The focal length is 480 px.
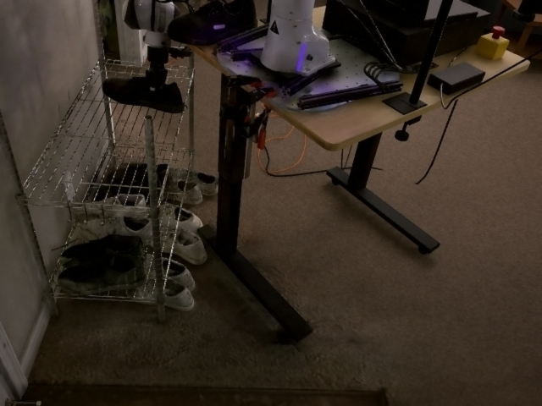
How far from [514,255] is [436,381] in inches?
34.13

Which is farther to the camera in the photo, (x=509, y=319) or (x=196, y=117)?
(x=196, y=117)

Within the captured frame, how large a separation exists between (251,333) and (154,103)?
0.928m

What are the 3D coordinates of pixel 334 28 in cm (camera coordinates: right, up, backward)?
(21.2, 57.9, -159.4)

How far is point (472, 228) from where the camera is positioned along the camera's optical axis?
2378mm

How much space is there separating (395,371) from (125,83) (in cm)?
144.0

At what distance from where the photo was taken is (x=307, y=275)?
2.038 m

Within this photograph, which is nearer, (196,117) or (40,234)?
(40,234)

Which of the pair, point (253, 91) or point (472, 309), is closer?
point (253, 91)

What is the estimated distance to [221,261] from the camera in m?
2.042

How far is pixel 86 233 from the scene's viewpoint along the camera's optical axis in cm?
182.4

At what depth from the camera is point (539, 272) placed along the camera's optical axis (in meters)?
2.199

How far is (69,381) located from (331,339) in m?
0.924

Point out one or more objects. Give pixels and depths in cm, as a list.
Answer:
- off-white trainer [191, 251]: 198.3 cm
- black shoe [141, 90]: 176.9 cm
- dark trainer [120, 276]: 166.5 cm
- power brick [457, 77]: 140.7 cm
- wire shelf rack [155, 220]: 143.9 cm

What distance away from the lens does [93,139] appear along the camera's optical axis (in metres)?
2.212

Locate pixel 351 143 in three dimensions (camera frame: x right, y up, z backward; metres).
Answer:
(0.199, 0.147, -1.185)

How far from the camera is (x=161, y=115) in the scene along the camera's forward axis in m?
2.842

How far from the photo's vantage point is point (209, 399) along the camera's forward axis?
1.597 meters
